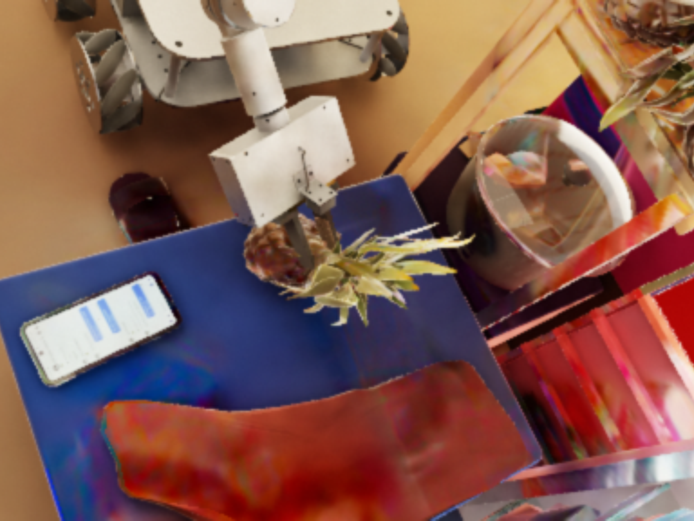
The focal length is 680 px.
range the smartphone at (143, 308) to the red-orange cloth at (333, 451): 28 cm.
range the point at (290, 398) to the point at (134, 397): 19 cm.
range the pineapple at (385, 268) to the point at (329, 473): 26 cm.
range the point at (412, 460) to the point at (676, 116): 48 cm.
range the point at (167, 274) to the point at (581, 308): 77 cm.
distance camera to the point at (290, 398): 85 cm.
